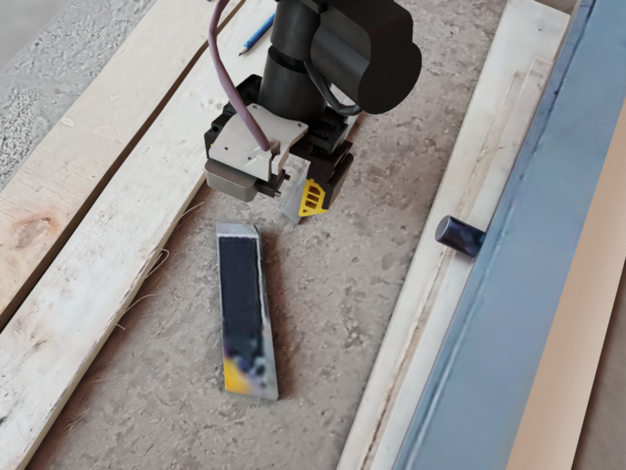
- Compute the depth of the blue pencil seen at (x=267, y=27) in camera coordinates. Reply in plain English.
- Somewhere near 30.0 inches.
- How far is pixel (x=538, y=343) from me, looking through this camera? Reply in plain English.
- Approximately 22.8 inches.
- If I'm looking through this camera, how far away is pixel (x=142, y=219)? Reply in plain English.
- It's 25.5 inches away.
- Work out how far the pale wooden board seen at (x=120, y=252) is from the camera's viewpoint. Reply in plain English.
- Roughly 24.8 inches.
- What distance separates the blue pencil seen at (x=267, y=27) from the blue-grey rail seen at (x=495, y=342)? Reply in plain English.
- Looks like 17.4 inches.
